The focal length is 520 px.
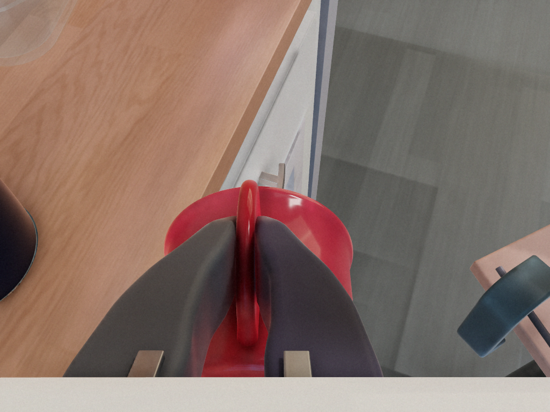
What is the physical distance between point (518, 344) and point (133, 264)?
1.12m

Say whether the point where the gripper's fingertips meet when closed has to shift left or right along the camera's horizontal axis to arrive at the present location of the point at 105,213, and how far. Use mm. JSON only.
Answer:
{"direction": "left", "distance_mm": 98}

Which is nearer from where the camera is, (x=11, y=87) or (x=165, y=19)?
(x=11, y=87)

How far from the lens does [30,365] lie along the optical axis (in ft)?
0.92

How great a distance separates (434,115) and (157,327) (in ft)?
5.02

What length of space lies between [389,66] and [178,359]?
164.0cm

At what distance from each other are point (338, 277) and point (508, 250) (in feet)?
1.08

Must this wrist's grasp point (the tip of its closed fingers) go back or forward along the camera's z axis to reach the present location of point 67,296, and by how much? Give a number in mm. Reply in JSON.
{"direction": "forward", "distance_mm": 125}

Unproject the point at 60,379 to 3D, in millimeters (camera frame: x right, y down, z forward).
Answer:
(-31, 25, 75)

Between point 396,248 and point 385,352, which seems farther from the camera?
point 396,248

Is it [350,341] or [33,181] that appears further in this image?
[33,181]

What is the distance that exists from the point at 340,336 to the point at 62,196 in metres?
0.28

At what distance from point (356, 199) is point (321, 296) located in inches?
50.67

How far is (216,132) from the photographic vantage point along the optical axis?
1.173 ft

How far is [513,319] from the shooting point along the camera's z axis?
0.38 m

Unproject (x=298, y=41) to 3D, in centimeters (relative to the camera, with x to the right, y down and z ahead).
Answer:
(2.4, -16.3, 51.3)

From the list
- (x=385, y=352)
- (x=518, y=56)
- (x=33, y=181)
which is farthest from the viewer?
(x=518, y=56)

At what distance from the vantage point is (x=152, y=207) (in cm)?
32.9

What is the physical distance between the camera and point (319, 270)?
125mm

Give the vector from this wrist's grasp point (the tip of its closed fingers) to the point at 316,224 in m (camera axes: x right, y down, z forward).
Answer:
(0.026, -0.003, 0.034)

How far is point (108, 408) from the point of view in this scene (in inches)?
2.65

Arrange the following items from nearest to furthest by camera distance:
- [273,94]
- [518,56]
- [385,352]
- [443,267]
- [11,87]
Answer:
[11,87] → [273,94] → [385,352] → [443,267] → [518,56]

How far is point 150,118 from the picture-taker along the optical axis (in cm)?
36.5

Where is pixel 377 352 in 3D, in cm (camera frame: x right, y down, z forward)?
(23.3, 33.5, 118.1)

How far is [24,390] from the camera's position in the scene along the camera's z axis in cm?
7.1

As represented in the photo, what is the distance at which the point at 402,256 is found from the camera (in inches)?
51.09

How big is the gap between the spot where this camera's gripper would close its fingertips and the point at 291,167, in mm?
510
